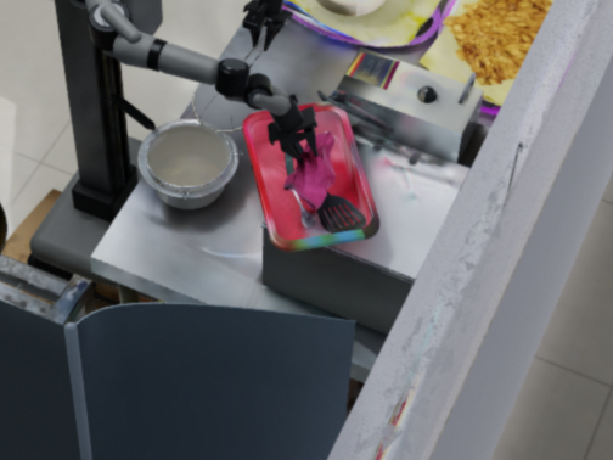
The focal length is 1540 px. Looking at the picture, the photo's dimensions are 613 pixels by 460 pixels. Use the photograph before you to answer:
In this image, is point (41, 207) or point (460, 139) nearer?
point (460, 139)

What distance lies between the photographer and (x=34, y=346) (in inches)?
97.26

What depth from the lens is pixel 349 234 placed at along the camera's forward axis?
123.54 inches

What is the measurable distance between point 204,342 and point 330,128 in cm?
98.1

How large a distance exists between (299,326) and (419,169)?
38.77 inches

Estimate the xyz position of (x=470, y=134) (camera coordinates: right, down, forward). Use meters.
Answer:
(0.357, -0.208, 3.372)

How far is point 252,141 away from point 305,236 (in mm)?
239

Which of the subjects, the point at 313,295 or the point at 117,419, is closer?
the point at 117,419

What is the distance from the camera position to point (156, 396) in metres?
2.633

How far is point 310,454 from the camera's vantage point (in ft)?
9.072

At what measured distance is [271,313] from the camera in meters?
2.400

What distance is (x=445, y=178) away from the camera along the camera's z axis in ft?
10.894

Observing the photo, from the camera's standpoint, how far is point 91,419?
2.637 meters

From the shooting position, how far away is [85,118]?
3992 mm

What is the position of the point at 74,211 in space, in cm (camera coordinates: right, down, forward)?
(-65.0, -5.3, 430.9)

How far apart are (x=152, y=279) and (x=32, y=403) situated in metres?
0.814

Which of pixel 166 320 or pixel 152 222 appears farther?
pixel 152 222
